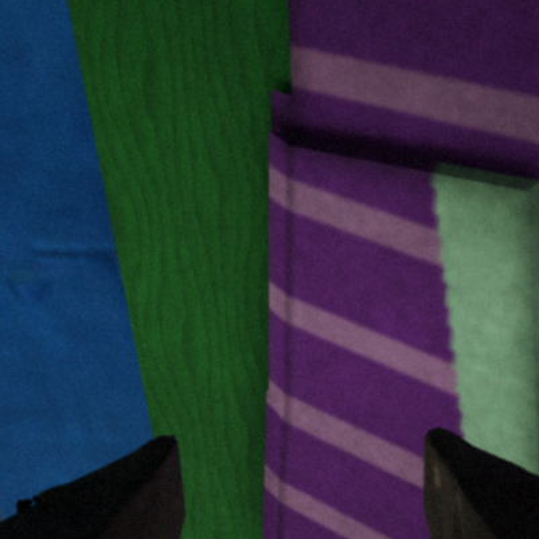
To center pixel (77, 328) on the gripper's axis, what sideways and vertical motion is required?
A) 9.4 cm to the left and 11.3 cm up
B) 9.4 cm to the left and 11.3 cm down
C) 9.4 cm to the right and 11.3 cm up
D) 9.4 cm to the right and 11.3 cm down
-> B
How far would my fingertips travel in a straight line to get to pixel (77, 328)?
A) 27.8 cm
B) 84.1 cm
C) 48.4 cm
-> A
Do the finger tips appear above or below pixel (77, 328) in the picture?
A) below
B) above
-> A
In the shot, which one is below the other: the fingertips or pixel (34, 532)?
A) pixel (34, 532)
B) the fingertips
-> A
